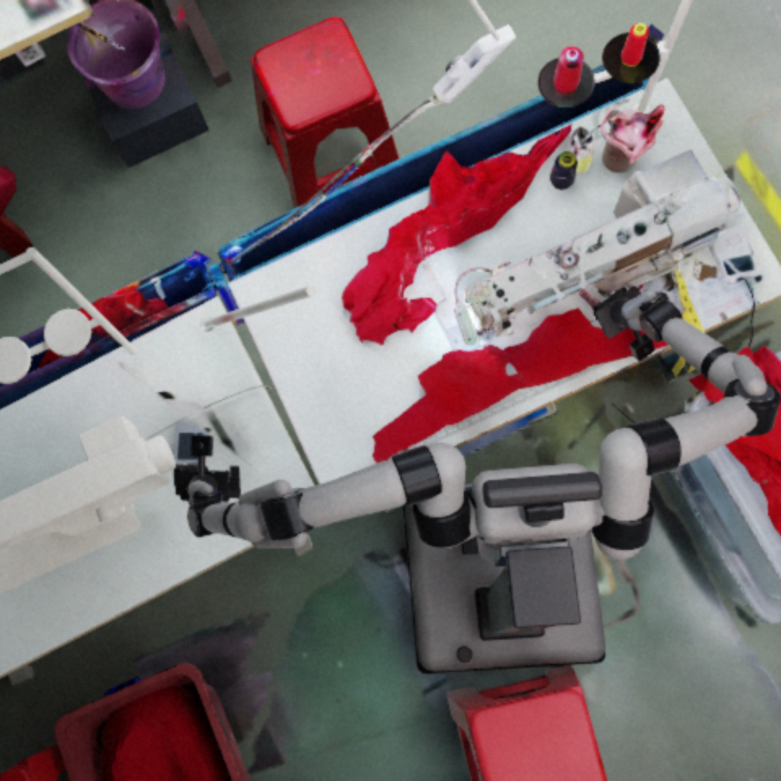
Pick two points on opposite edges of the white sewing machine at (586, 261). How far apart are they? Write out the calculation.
Actual size ≈ 62.7 cm
Opposite edges: (449, 342), (720, 184)
Size in pixels = √((720 − 449)² + (342 − 184)²) = 314 px
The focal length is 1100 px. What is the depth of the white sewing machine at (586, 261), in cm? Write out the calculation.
Depth = focal length × actual size / size in pixels = 1100 × 62.7 / 314 = 219.6 cm
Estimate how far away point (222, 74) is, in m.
3.419
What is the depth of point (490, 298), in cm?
217.8
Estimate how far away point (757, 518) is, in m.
2.338
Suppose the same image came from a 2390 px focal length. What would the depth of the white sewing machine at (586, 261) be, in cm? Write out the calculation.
Depth = focal length × actual size / size in pixels = 2390 × 62.7 / 314 = 477.2 cm
